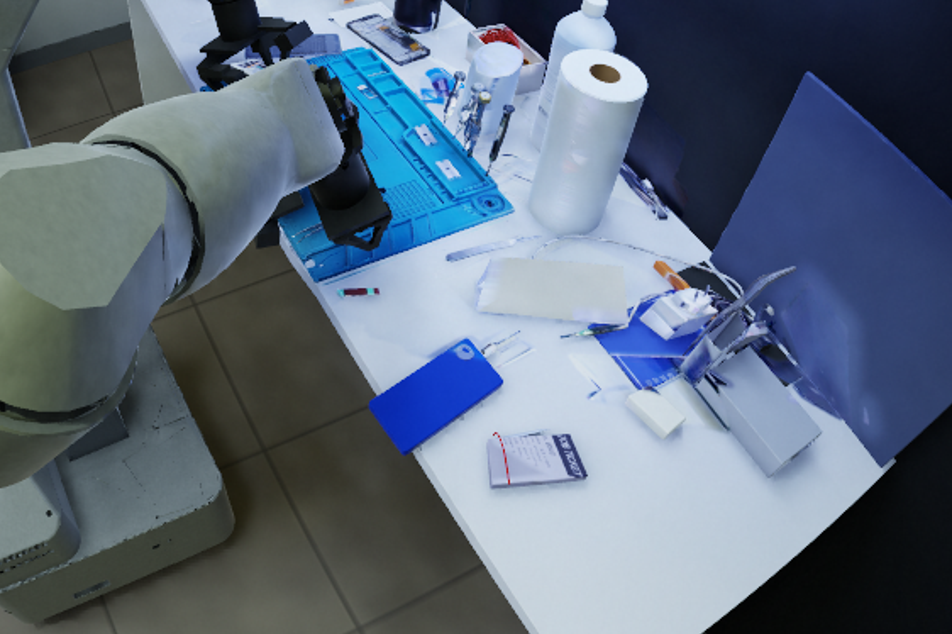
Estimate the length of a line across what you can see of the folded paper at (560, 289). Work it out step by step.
Real span ≈ 18.3 cm
Opposite edges: (476, 282), (624, 295)
Span in pixels = √((624 - 476)² + (295 - 282)²) = 149 px
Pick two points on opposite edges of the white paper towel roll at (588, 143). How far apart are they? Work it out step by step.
Real span ≈ 10.3 cm
Opposite edges: (545, 133), (624, 152)
Span in pixels = √((624 - 545)² + (152 - 133)²) = 81 px
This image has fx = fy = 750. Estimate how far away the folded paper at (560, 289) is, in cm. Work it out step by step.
Depth = focal length × real span / span in pixels = 750 × 18.3 / 149 = 92.1 cm
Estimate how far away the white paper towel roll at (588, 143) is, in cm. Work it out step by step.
Depth = focal length × real span / span in pixels = 750 × 10.3 / 81 = 95.4 cm
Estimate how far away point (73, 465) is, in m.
1.237
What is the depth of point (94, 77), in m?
2.367
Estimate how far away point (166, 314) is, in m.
1.763
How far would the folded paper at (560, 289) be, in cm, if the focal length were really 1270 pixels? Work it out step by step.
Depth = focal length × real span / span in pixels = 1270 × 18.3 / 149 = 156.0 cm
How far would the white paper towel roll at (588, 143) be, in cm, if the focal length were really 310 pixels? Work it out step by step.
Depth = focal length × real span / span in pixels = 310 × 10.3 / 81 = 39.4 cm
